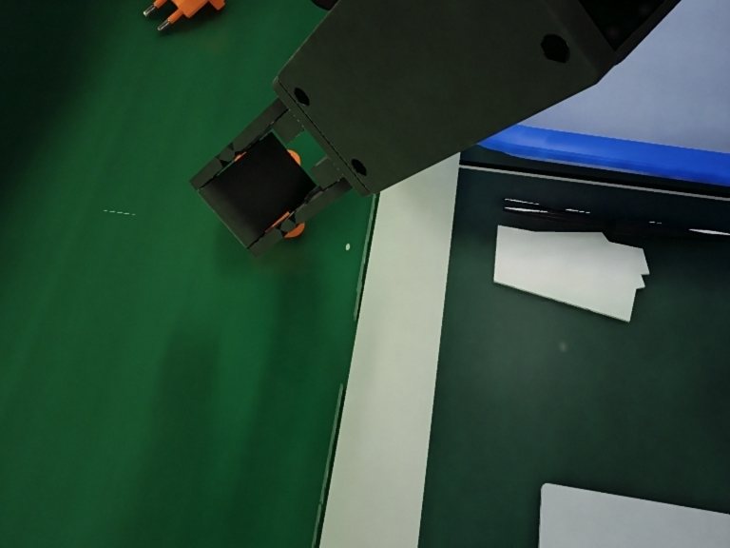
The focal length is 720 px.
<question>Can you tell how far the blue tray seen at column 657, row 157 is from the camera, in mm?</question>
<answer>344 millimetres</answer>
<question>How far is the spot at column 718, row 244 from where the picture was taken, in mm?</question>
<answer>377 millimetres</answer>
<question>Could you figure out which of the spot at column 483, row 123 and the spot at column 593, row 501 is farther away?</question>
<answer>the spot at column 593, row 501</answer>
<question>Give me the depth of the spot at column 62, row 474. In mm, please.</question>
<answer>320 millimetres</answer>
